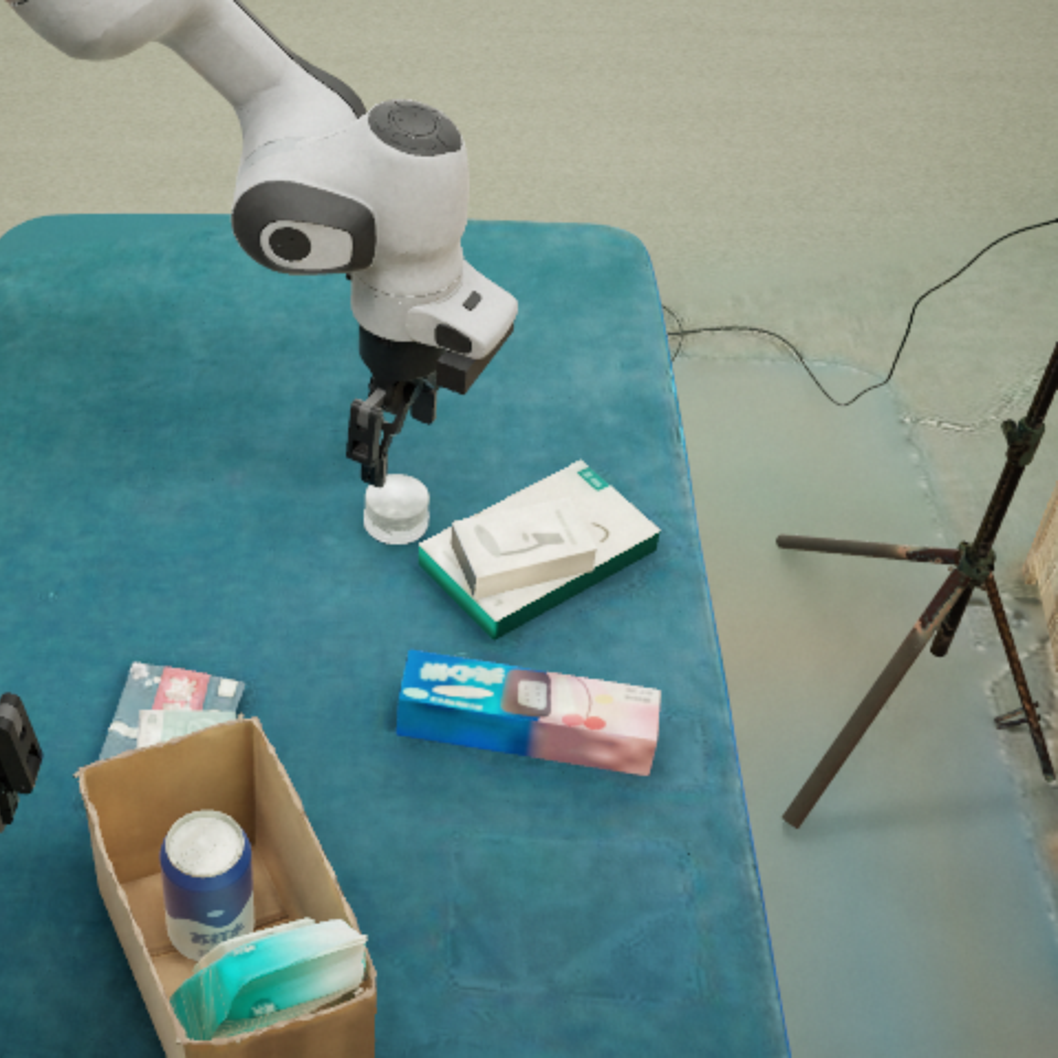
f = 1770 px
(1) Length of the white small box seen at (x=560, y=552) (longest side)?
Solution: Looks like 0.4 ft.
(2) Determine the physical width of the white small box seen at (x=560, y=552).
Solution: I'd estimate 0.2 ft.
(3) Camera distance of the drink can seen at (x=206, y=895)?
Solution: The depth is 4.0 ft.
